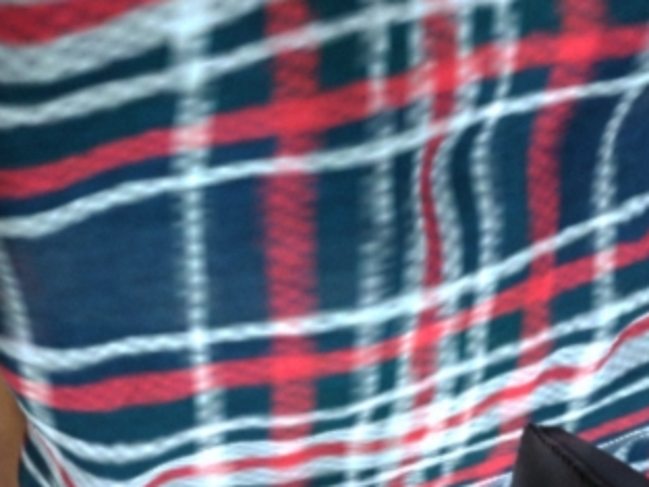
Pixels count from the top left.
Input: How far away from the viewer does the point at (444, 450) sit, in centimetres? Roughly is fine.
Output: 13
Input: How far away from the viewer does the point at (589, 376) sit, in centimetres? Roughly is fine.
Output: 13
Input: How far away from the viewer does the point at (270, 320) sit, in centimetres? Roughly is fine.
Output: 10
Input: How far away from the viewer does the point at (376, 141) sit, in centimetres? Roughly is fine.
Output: 9
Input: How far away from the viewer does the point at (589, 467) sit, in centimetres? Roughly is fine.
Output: 8
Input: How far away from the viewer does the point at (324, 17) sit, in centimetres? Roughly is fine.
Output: 8
